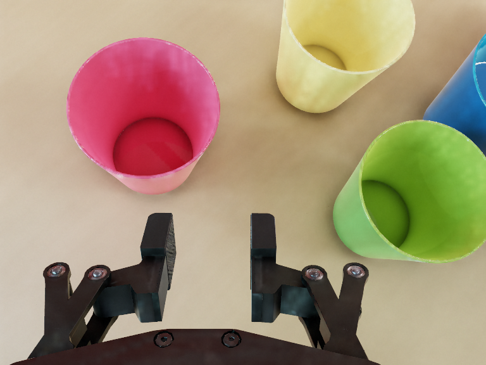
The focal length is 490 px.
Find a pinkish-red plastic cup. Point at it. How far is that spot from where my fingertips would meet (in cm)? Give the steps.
Where the fingertips would meet: pixel (211, 238), depth ≈ 16.8 cm
Pinkish-red plastic cup: pixel (169, 124), depth ≈ 32.6 cm
Forward = object depth - fingertip depth = 32.6 - 16.8 = 15.8 cm
Right of the fingertips ≈ -3.8 cm
Down from the fingertips ≈ -5.7 cm
Total distance = √(forward² + right² + down²) = √(15.8² + (-3.8)² + (-5.7)²) = 17.2 cm
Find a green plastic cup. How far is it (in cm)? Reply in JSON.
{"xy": [411, 217], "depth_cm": 32.8}
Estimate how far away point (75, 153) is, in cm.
31.7
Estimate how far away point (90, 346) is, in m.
0.116
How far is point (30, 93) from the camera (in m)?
0.323
